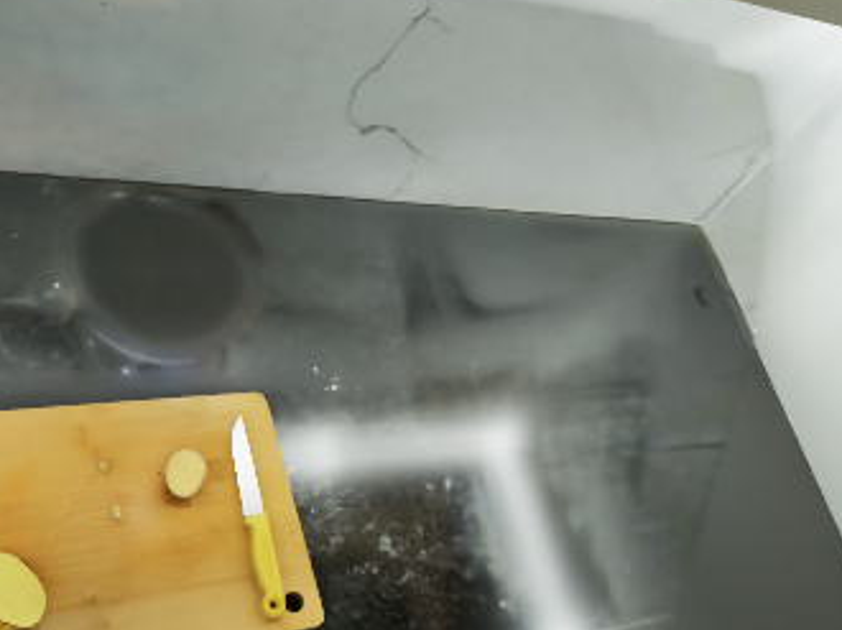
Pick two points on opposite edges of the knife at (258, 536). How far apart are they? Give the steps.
Physical size: about 19.2 cm
Edge pixels: (234, 421), (275, 617)
Apparent size = sqrt((275 - 234)^2 + (617 - 421)^2) = 200 px
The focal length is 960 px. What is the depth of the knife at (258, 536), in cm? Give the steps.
Distance from the camera = focal length * physical size / apparent size = 960 * 19.2 / 200 = 92.2 cm
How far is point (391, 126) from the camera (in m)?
1.052
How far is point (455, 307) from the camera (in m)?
1.141
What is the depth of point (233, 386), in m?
0.954
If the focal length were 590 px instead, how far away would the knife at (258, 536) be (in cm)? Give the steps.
Distance from the camera = focal length * physical size / apparent size = 590 * 19.2 / 200 = 56.6 cm
